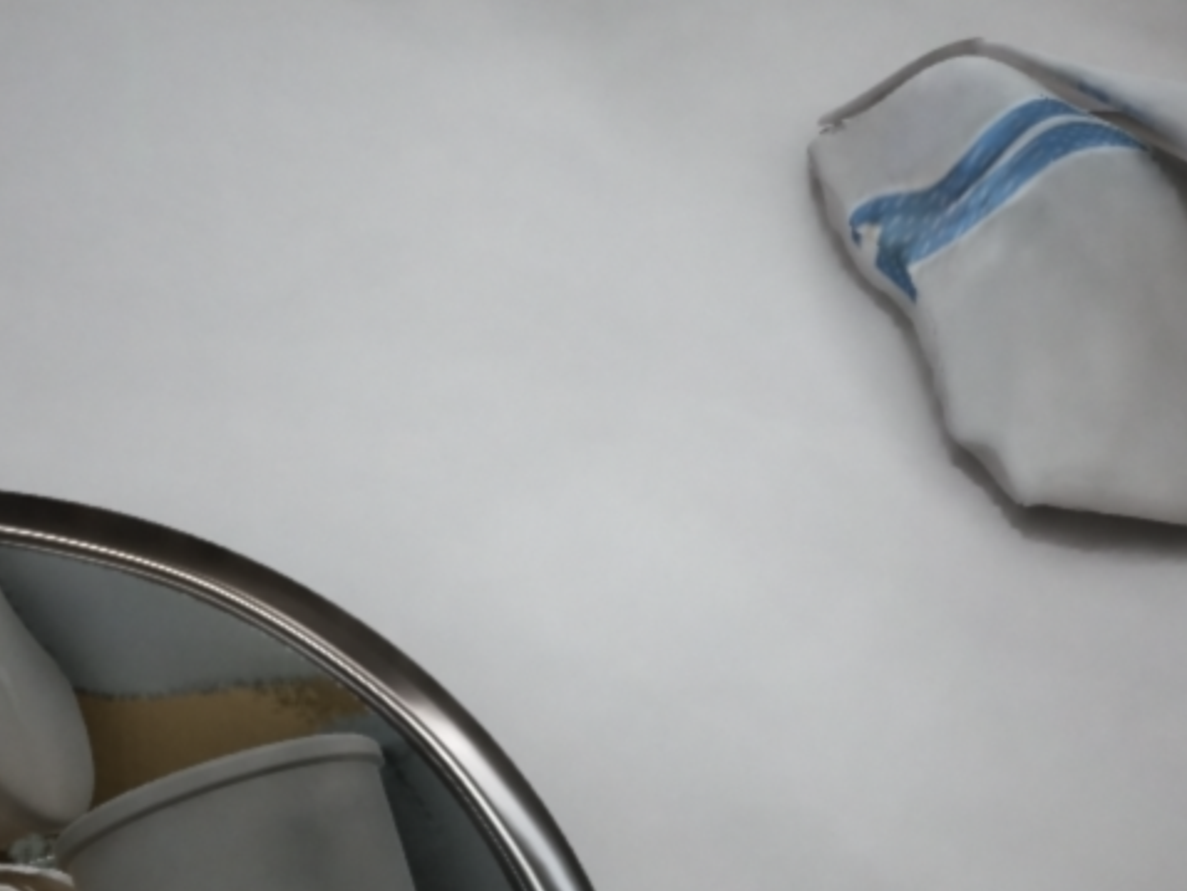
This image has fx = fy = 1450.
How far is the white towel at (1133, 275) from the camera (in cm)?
34.4
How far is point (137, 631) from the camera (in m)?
0.21
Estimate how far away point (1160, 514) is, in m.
0.35
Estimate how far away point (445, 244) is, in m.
0.38
